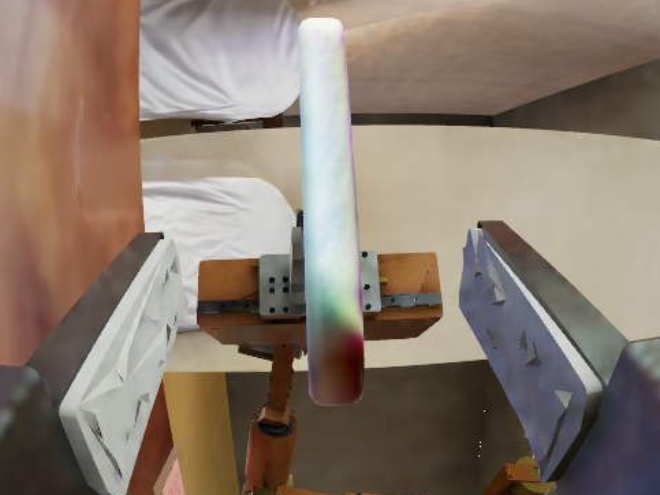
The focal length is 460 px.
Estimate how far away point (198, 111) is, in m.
1.218
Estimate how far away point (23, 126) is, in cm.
28.0
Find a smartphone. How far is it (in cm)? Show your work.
Pixel: (336, 162)
Endpoints: (303, 212), (356, 210)
Size in the image = sqrt((356 - 303)^2 + (212 - 210)^2) = 53 px
Real size: about 1.0 cm
Depth = focal length * real size / size in the image = 460 * 1.0 / 53 = 8.7 cm
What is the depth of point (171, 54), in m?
1.176
